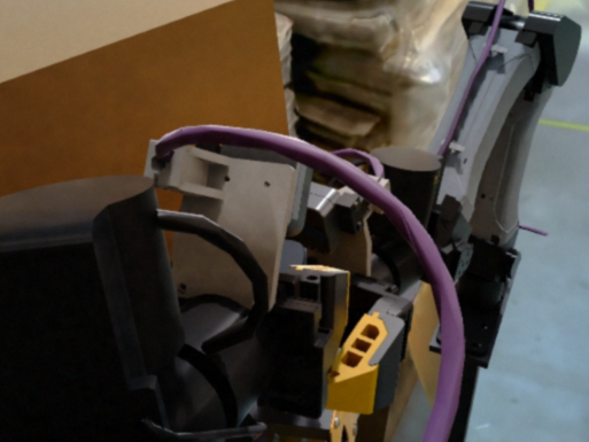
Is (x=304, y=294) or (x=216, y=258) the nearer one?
(x=216, y=258)

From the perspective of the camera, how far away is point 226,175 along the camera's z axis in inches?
10.65

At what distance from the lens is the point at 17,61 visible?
14.98 inches

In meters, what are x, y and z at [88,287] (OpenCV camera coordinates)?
(-0.054, 0.018, 0.157)

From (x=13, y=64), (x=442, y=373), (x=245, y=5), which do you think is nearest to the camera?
(x=442, y=373)

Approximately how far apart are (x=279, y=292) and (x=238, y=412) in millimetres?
60

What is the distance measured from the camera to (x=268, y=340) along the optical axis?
273 mm

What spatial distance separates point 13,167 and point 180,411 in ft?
0.79

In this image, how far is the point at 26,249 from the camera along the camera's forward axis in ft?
0.50

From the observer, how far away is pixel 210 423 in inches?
8.71

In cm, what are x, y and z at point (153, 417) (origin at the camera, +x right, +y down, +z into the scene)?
(-4.1, 5.7, 16.9)

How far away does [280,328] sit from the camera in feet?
0.92

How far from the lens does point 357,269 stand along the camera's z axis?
0.41 metres

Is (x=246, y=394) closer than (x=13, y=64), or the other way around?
(x=246, y=394)

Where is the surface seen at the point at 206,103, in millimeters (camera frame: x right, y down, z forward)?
(-70, -93, 467)

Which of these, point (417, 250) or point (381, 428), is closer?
point (417, 250)

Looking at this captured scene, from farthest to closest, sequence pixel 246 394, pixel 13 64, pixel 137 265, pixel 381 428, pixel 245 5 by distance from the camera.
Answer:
pixel 381 428 > pixel 245 5 > pixel 13 64 > pixel 246 394 > pixel 137 265

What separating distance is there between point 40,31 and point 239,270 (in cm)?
26.6

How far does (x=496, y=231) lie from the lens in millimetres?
697

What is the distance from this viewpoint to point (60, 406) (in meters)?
0.17

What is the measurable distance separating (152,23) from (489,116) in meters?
0.30

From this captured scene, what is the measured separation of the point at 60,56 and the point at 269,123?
0.629 feet

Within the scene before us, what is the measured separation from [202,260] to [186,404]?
77 millimetres
